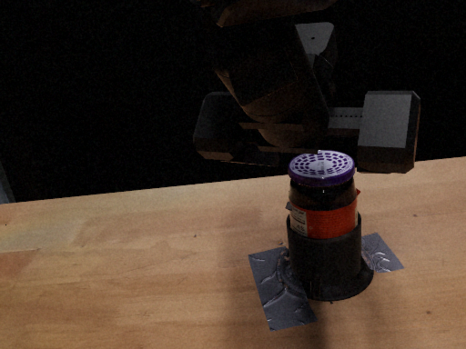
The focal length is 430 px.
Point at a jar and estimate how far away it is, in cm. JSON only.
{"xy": [329, 219], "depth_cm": 41.9}
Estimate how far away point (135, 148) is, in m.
0.97
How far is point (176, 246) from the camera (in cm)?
56.5
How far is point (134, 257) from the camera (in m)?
0.56
